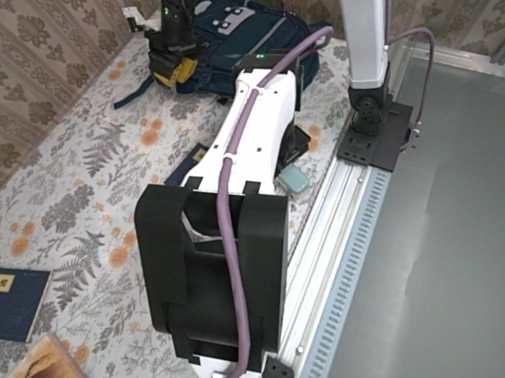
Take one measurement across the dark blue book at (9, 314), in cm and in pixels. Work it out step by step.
Real size ~ 13.7 cm
Edge pixels: (8, 340), (13, 268)
Size in pixels = sqrt((13 - 8)**2 + (340 - 268)**2) = 72 px
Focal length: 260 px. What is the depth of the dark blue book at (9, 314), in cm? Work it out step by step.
Depth = focal length * real size / size in pixels = 260 * 13.7 / 72 = 49.5 cm
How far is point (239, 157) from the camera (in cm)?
17.2
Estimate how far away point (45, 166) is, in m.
0.65
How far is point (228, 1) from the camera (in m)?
0.77
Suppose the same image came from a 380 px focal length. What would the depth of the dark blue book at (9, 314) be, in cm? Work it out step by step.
Depth = focal length * real size / size in pixels = 380 * 13.7 / 72 = 72.3 cm
